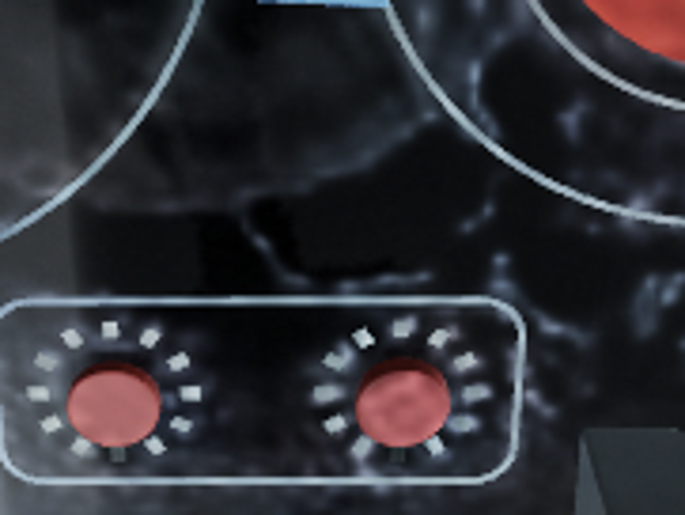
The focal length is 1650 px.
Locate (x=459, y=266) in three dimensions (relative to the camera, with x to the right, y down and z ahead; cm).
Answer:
(1.5, 0.1, 20.7)

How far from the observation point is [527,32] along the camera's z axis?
191 millimetres

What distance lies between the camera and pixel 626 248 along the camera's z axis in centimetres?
20.6

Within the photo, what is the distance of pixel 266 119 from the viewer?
0.645 feet

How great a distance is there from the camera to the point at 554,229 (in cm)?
20.5

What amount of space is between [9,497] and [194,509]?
25 mm

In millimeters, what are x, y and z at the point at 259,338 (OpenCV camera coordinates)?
(-11, 10, 212)

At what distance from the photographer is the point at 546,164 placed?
20.0 centimetres

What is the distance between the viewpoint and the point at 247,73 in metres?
0.19

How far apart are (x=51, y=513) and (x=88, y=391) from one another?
0.92 inches

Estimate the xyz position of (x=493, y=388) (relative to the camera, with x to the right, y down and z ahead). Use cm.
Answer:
(2.0, 1.7, 21.7)

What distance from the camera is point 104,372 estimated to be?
8.29 inches

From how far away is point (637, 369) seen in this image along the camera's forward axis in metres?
0.22

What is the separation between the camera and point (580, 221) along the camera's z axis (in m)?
0.20
